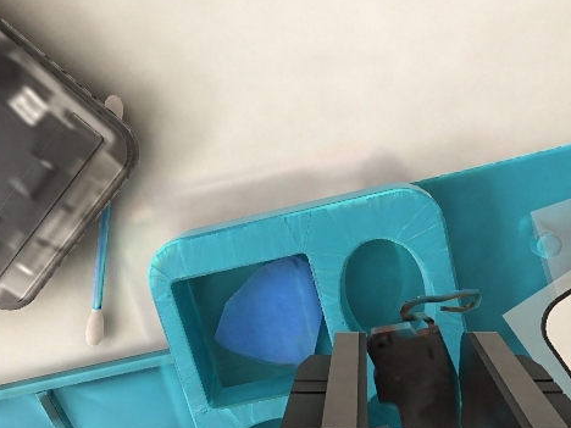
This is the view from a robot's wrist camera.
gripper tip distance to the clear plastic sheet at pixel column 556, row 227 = 7 centimetres
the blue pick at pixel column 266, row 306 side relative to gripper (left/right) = Left
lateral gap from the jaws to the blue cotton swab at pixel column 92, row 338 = Left by 10 centimetres
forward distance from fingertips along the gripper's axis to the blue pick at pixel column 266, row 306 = 5 centimetres
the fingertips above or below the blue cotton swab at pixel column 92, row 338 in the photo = Below
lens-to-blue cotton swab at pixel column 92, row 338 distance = 15 centimetres
